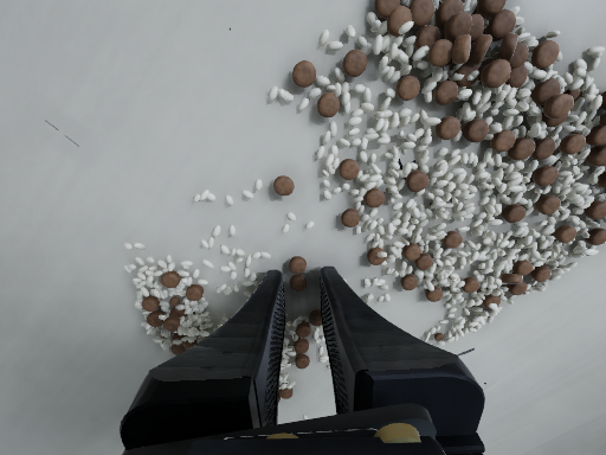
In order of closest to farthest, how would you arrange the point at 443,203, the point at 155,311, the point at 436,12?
the point at 436,12, the point at 443,203, the point at 155,311

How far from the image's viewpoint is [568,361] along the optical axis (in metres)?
0.16

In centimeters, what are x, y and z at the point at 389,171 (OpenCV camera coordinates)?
(3.2, -2.1, 10.5)

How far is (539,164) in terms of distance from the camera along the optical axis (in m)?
0.11

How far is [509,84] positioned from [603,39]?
3.2 centimetres

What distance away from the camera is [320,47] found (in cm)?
9.0

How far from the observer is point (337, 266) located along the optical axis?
124mm

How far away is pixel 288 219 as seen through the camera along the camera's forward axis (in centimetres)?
11.4

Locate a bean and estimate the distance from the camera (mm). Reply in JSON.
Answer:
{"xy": [444, 13], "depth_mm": 83}

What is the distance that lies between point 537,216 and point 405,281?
60 mm

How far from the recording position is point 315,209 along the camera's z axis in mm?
113

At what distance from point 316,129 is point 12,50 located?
0.10 metres

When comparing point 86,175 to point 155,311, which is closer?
point 86,175

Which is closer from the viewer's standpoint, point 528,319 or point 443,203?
point 443,203

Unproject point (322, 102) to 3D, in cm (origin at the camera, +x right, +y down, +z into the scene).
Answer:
(0.6, -4.1, 9.2)

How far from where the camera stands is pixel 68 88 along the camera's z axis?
9.2cm

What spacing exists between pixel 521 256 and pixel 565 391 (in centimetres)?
11.2

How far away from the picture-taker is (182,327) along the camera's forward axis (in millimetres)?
126
